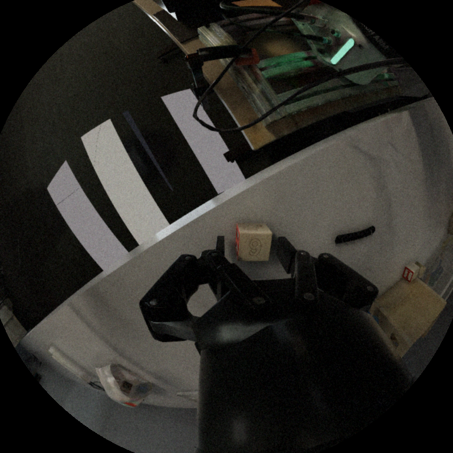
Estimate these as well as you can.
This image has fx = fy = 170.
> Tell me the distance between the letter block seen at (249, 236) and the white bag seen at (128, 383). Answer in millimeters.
587 mm.
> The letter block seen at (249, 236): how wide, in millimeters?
34 mm.
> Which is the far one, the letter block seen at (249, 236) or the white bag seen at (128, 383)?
The white bag.
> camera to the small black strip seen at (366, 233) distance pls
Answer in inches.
6.8 in.
